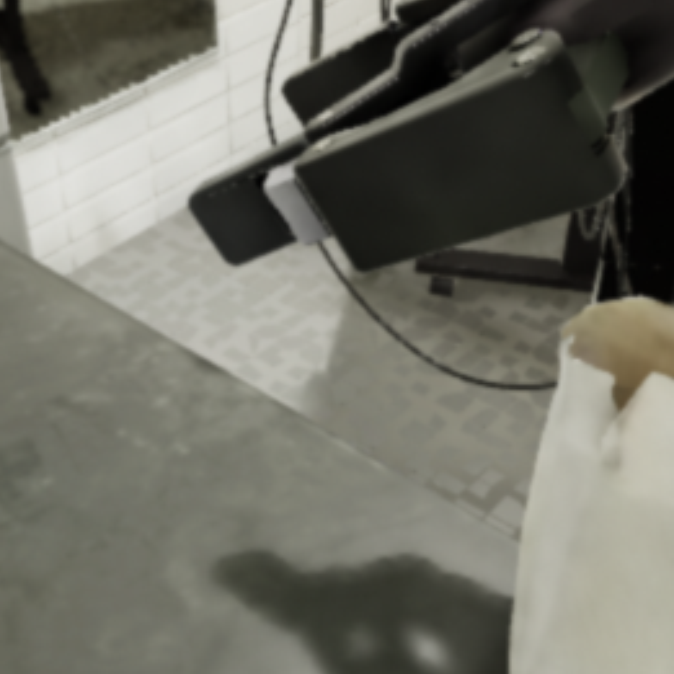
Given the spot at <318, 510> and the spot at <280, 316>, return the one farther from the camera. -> The spot at <280, 316>.
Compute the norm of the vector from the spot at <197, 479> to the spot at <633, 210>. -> 74.0 centimeters.
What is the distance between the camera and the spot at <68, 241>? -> 204.6 centimeters.
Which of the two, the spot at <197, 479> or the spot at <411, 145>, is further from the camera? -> The spot at <197, 479>.
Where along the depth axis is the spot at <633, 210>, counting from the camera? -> 101.6 centimeters.
